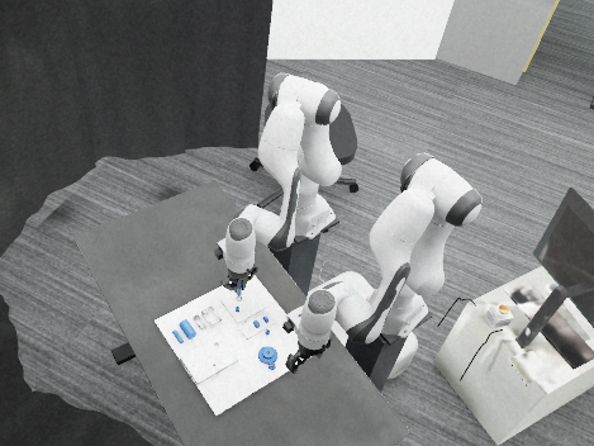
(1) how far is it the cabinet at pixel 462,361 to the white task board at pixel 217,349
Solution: 120 centimeters
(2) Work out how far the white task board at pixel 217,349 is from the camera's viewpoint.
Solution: 189 centimeters
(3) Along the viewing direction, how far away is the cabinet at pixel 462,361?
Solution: 259 centimeters
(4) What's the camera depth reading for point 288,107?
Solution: 167 centimeters
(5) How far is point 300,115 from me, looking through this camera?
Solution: 167 centimeters
